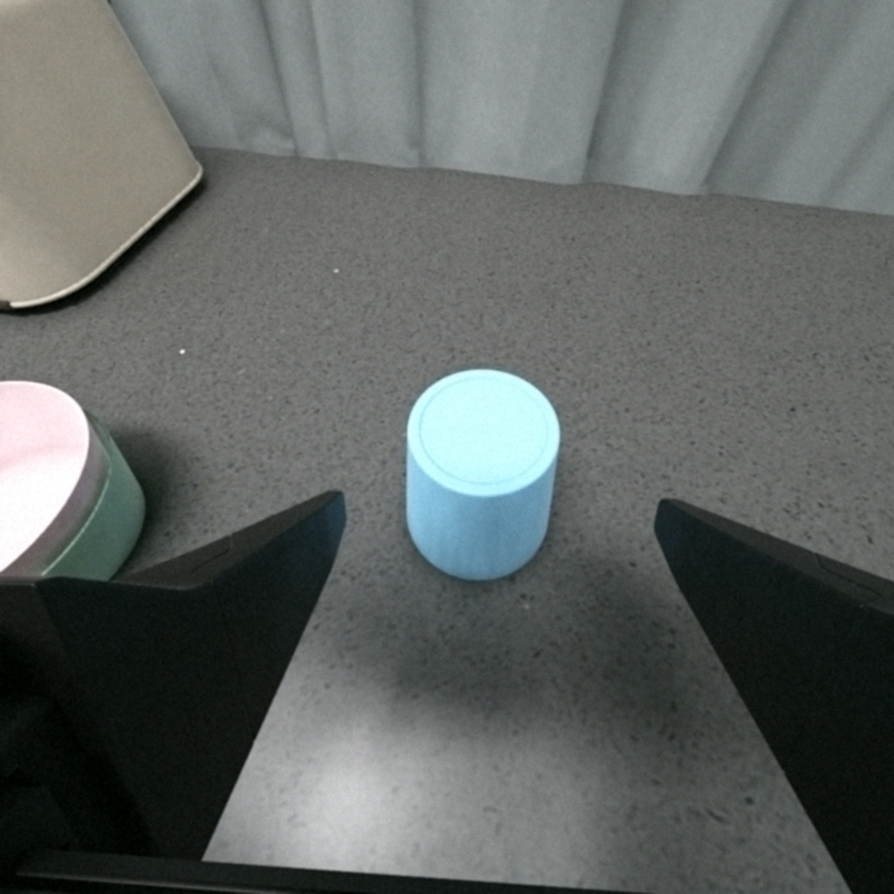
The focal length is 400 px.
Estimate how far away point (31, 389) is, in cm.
19.2
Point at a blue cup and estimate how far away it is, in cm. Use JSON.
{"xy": [472, 477], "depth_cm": 13.5}
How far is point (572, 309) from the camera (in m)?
0.291
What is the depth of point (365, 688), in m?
0.172
